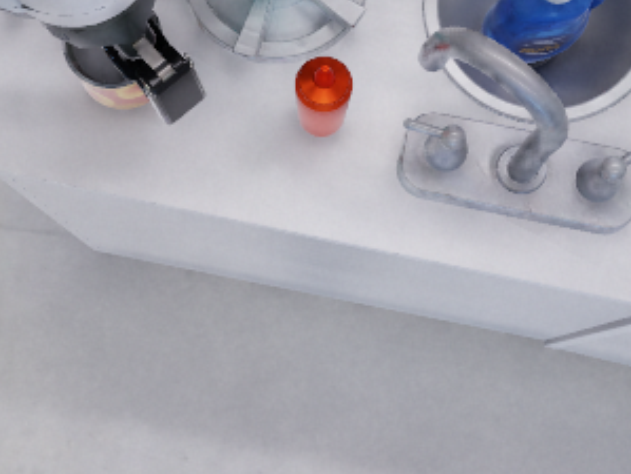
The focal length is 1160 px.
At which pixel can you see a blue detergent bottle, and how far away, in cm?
(526, 30), 79.0 cm

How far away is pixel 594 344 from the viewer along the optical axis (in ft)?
3.61

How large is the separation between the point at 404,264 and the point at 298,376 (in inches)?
14.84

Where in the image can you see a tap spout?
(518,70)

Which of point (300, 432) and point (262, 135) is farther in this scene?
point (300, 432)

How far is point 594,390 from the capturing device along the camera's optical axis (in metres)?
1.22

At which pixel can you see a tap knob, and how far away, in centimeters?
(450, 144), 72.6 centimeters

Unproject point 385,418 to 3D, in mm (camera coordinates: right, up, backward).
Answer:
(71, -186, -1207)

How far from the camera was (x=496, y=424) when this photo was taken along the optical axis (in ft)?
3.96

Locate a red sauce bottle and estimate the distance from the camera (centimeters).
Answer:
(323, 85), 70.1 centimeters

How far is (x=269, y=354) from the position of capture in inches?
47.83

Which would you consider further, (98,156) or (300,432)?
(300,432)

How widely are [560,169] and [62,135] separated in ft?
1.11

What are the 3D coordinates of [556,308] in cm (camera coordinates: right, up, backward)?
(19.2, -5.7, -94.7)

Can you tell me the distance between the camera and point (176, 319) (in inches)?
47.99

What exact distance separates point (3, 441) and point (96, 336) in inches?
5.64

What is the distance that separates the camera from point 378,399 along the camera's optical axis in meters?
1.21

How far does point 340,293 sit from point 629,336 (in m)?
0.30

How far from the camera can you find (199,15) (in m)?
0.79

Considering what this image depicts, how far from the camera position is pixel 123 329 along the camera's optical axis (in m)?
1.22
